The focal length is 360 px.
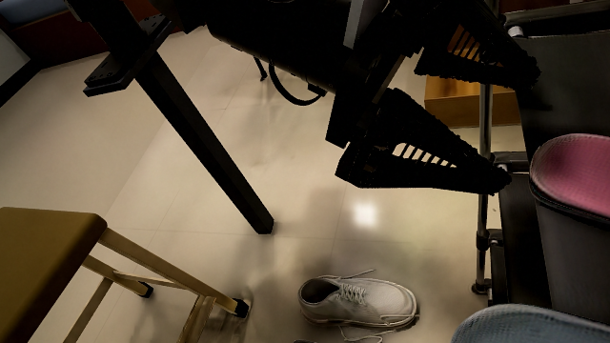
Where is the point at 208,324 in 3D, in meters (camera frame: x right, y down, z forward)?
(-0.232, 0.367, 0.873)

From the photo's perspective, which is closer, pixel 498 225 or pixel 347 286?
pixel 347 286

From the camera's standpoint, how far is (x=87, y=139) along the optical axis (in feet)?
5.693

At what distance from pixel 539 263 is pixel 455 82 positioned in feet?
2.363

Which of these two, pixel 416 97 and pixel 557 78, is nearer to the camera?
pixel 557 78

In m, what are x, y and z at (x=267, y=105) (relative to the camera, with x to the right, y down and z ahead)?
(-0.146, -0.256, 1.405)

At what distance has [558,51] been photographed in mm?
286

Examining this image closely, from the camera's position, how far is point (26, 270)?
517 mm

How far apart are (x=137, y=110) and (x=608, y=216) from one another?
73.40 inches

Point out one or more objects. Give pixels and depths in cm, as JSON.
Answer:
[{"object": "off-white shoe", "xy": [317, 294], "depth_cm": 80.7}, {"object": "brown stool", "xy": [25, 244], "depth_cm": 56.0}]

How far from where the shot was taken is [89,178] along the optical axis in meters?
1.496

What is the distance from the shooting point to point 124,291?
1.032 metres

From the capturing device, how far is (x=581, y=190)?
0.202m

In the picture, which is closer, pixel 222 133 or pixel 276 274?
pixel 276 274

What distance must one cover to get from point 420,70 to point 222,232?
880 mm

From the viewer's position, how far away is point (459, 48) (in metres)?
1.050

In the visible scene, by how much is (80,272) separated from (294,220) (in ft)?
2.360

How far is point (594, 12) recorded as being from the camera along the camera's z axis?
298 millimetres
